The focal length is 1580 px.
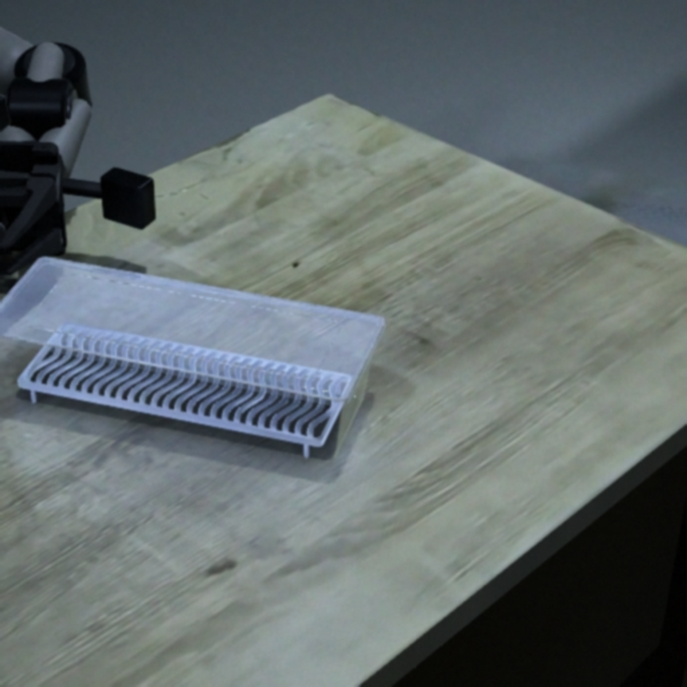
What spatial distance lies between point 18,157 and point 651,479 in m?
0.610

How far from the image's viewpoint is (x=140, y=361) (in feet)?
3.706

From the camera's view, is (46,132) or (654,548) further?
(654,548)

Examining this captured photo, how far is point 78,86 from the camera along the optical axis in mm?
1411

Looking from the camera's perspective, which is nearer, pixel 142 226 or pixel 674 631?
pixel 142 226

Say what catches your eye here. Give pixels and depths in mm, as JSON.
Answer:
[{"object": "translucent plastic lid", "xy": [75, 301], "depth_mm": 1193}, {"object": "rectangular container", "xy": [197, 404], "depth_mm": 1146}]

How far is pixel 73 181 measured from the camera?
4.359 ft

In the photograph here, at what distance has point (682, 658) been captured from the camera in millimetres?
1571

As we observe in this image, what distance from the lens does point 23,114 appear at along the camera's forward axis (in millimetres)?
1356

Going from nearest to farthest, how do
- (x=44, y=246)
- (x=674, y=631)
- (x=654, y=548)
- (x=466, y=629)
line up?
(x=466, y=629), (x=44, y=246), (x=654, y=548), (x=674, y=631)

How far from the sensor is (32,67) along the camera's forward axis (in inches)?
54.37

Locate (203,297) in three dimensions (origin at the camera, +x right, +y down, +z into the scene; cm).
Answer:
(-10.7, -3.5, 120.0)

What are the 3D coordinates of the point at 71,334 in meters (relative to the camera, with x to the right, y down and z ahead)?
(-0.199, -0.006, 1.156)

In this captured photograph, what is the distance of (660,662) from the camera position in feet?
5.231

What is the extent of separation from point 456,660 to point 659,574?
0.360 meters

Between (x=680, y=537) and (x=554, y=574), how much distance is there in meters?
0.251

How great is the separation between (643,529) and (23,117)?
0.657m

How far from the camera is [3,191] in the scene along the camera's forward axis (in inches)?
50.27
